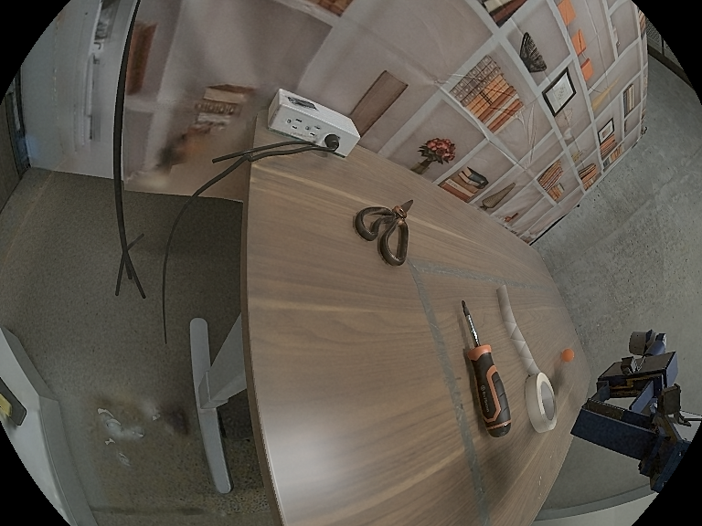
Roughly how much farther back than the white power strip near (322,124) is the spot at pixel (378,142)? Answer: 13.1 cm
When you look at this picture and think about how far things are from the camera, which would you say is nearer, the white masking tape near (537,404) or the spot at pixel (189,430)? Answer: The white masking tape near (537,404)
Is the spot at pixel (393,341) at less than 30 cm from the camera? (yes/no) Answer: Yes
What's the depth of the scissors near (395,213) in this frame? Answer: 37.7 cm
Checking: how far is the spot at pixel (544,441) from my camera right now? Answer: 32.1 cm
